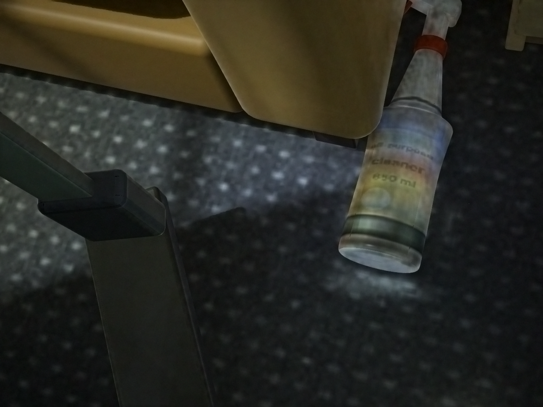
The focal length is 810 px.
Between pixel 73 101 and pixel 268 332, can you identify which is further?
pixel 73 101

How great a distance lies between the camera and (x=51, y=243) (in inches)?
34.55

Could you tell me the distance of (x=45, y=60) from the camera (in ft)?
2.498

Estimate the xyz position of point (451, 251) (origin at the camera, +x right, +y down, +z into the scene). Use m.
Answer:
(0.175, 0.047, 0.795)

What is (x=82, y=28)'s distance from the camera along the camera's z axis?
2.188ft

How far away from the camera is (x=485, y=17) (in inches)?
34.02

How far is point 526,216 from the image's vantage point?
2.597 ft

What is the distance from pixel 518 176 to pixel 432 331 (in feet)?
0.581

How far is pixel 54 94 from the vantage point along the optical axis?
93.5 cm

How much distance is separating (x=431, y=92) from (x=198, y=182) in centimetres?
26.0

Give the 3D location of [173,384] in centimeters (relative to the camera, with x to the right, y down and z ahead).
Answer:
(-8.3, 15.2, 68.4)

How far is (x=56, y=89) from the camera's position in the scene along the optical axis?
93.7 centimetres

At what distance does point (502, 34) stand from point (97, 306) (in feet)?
1.672

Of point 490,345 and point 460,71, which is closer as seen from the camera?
point 490,345

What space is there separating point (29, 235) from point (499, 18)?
1.821 feet

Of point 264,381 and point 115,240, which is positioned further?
point 264,381

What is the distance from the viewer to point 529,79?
2.736 feet
